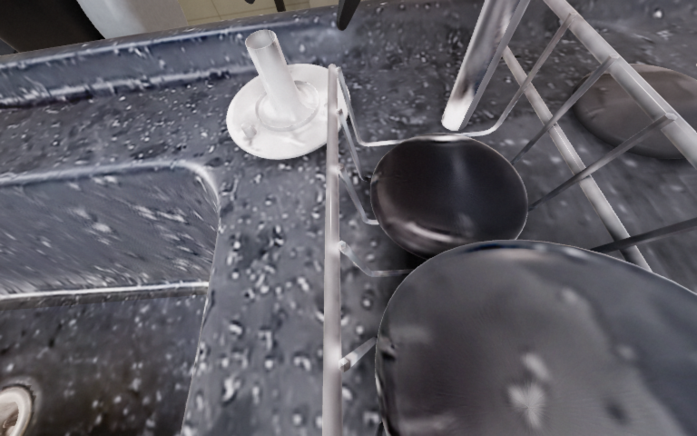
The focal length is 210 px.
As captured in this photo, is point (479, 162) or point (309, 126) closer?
point (479, 162)

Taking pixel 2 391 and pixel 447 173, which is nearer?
pixel 447 173

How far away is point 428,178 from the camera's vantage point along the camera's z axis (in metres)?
0.087

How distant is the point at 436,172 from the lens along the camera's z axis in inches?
3.47

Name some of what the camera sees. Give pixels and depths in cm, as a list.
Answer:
- black sink basin (56,244): 18.5 cm
- small black disc (417,213): 8.1 cm

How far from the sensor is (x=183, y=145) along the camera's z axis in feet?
0.486

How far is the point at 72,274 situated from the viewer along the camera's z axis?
21.4cm

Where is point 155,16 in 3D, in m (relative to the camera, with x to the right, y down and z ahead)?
(-0.260, -0.271, 0.286)

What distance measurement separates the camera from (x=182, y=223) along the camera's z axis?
17.1 centimetres

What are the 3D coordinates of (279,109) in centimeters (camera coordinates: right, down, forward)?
(-4.3, -6.7, 13.0)

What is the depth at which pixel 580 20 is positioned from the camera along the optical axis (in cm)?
6.4

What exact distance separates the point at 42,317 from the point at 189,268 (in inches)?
6.64

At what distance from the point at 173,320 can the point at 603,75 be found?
380 mm

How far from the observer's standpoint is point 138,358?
0.195 m

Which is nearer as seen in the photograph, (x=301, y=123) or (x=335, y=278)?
(x=335, y=278)

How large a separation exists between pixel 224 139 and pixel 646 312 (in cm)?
19.2

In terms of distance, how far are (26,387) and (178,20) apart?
47.9 centimetres

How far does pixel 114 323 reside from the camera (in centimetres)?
21.0
